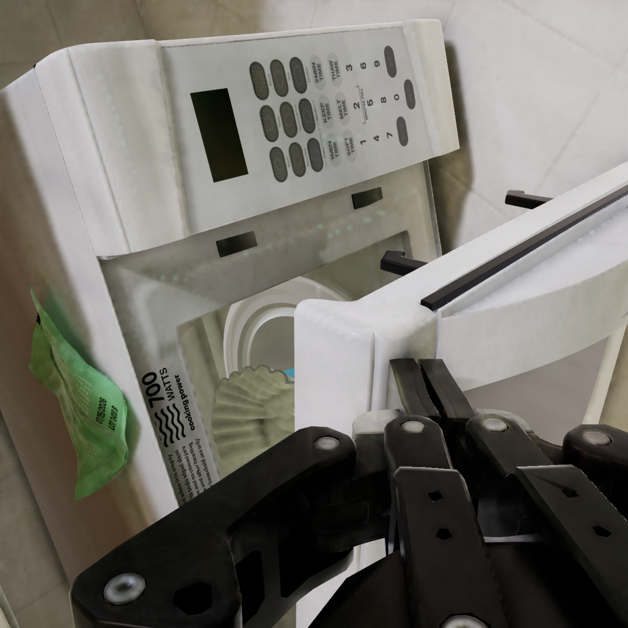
How distant is the green packet at (74, 380) from the gripper fingertips, in centimetres? Leave out the unit.
19.3

my fingertips and point (240, 222): how far apart, in centimetres? Leave out the unit.
16.9

Does point (600, 98) appear on the left or right relative to the tool tip?
right

Can you tell me the distance from the gripper's fingers to point (412, 288), in centimetres? Leave out the unit.
3.5

Tell me how far into the scene point (600, 98) sits, measured from the camera. [centimetres] Leave out the unit.
34.2

